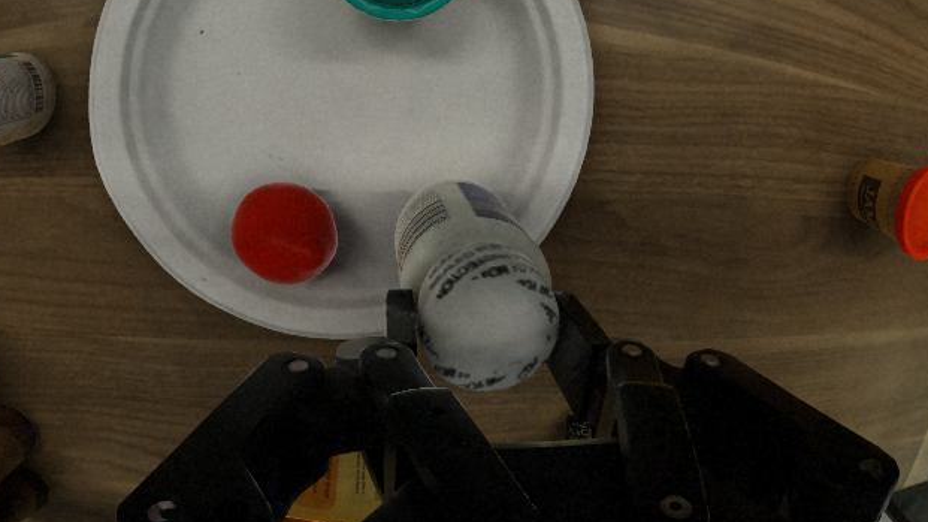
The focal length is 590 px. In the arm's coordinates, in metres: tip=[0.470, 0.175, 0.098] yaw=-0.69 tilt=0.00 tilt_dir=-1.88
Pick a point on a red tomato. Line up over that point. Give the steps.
Red tomato: pixel (305, 241)
Where the gripper would land: (453, 250)
Offset right in the picture ≈ -0.058 m
Offset up in the picture ≈ 0.003 m
Picture right, in the arm's axes = (cos(yaw), sin(yaw)) = (cos(-0.69), sin(-0.69)) = (0.771, -0.637)
Picture up, in the arm's axes = (-sin(yaw), cos(yaw)) = (0.637, 0.771)
Move = offset right * picture right + offset up * picture up = -0.058 * (0.771, -0.637) + 0.003 * (0.637, 0.771) = (-0.043, 0.039) m
New position = tip + move = (0.470, 0.175) + (-0.043, 0.039) = (0.427, 0.214) m
Distance to move = sqrt((-0.043)^2 + 0.039^2) = 0.058 m
Lined up before the move (within 0.02 m)? 0.058 >= 0.02, so no
